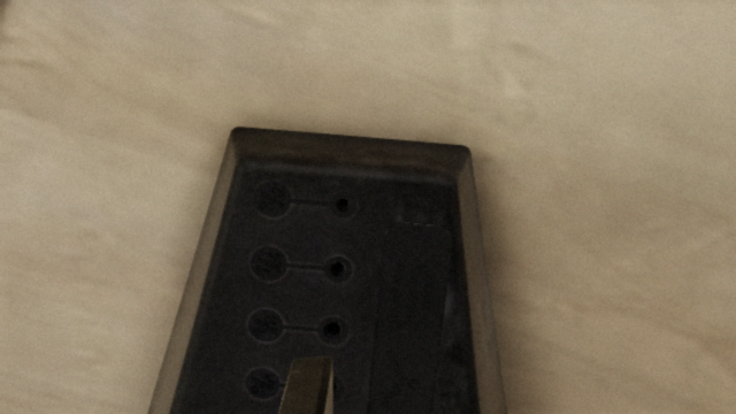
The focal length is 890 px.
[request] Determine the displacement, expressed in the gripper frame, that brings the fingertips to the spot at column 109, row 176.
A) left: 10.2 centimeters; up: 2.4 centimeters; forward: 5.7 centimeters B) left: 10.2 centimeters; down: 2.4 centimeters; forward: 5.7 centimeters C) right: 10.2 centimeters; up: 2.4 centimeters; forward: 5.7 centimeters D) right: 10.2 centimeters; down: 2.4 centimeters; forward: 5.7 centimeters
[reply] A
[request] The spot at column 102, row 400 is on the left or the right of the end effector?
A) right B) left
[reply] B
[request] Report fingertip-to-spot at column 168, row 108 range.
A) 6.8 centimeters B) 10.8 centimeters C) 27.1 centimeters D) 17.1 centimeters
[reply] B
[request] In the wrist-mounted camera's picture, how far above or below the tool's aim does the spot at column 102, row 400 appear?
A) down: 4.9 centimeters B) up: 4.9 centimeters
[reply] A
